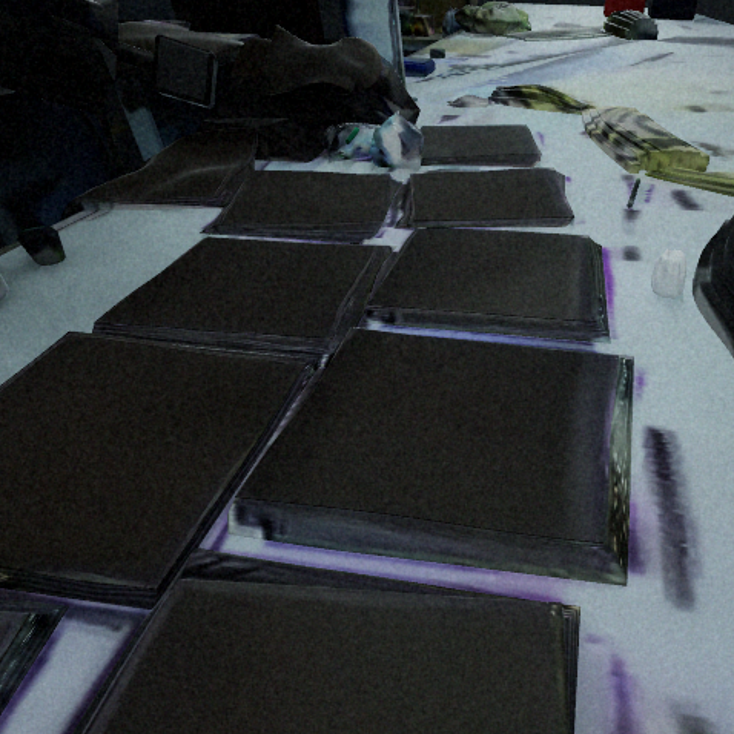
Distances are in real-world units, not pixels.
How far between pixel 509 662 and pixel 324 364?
29.2 centimetres

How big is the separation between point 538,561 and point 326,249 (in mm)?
458

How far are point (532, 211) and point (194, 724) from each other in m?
0.637

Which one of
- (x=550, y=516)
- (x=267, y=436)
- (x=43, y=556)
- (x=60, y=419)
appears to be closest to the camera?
(x=550, y=516)

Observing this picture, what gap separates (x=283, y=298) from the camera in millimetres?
561

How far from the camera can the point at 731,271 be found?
0.438m

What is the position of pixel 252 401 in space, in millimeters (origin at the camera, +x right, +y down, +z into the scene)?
(-72, 27, 430)

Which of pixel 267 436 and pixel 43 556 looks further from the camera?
pixel 267 436

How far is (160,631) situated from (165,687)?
0.094 feet

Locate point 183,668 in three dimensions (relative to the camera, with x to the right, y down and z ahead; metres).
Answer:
(-0.075, 0.136, 0.265)

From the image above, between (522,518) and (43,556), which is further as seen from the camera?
(43,556)

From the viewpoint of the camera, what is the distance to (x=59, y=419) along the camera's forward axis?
43.8 centimetres

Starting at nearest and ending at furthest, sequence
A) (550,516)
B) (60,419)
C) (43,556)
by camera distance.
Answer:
1. (550,516)
2. (43,556)
3. (60,419)

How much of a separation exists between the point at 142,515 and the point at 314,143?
0.791 meters

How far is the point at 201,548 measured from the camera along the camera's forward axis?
0.337 metres

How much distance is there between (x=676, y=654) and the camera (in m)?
0.225

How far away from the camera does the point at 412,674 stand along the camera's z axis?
0.773ft

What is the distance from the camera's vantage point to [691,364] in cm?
39.8

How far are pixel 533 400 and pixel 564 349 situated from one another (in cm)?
8.7

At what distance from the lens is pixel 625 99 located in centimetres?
124.6

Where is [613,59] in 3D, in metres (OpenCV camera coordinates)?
(0.878, -1.076, 1.771)

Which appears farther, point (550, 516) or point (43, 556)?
point (43, 556)

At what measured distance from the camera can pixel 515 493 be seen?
12.42 inches
